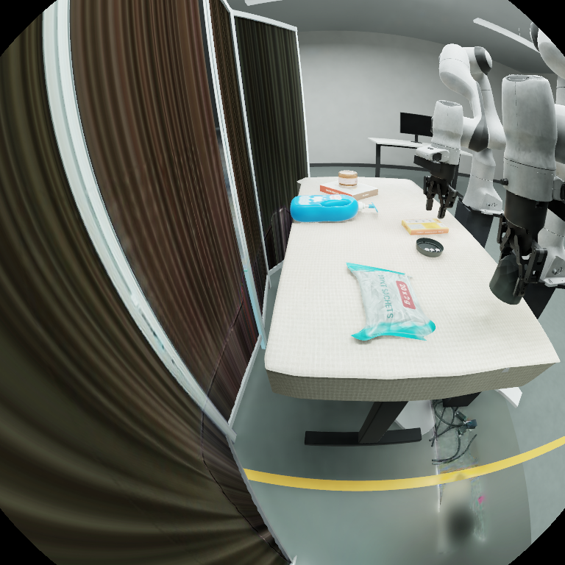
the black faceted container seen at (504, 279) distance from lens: 30.0 cm
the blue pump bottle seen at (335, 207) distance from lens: 73.5 cm
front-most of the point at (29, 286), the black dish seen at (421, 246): The point at (29, 286)
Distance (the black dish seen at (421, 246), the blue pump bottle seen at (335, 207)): 28.4 cm
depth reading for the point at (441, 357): 34.2 cm
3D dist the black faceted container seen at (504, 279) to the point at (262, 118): 132.7 cm
